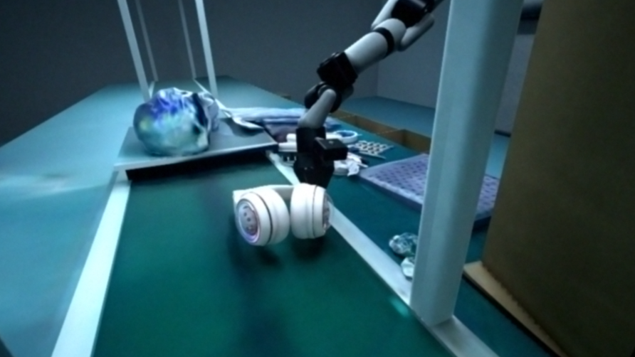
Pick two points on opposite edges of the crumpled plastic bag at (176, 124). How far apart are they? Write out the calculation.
Real size ≈ 18.7 cm
Opposite edges: (176, 88), (176, 155)
Apparent size = 155 - 88 = 67 px
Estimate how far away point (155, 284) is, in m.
0.46
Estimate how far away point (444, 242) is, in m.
0.31
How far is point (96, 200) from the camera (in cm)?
71.6
